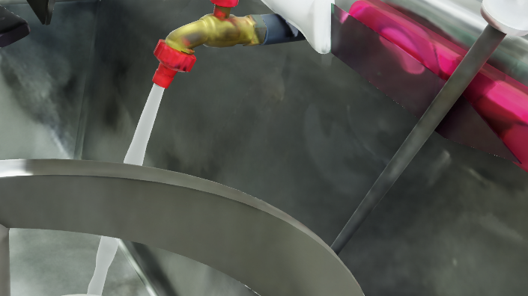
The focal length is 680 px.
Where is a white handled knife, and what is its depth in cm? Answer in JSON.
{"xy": [395, 78], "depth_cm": 47.9}
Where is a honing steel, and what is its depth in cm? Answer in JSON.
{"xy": [512, 19], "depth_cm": 37.5}
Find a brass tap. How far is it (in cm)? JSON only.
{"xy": [233, 33], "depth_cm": 53.6}
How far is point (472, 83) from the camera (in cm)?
42.7
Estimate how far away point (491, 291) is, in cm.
45.3
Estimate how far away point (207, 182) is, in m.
0.302
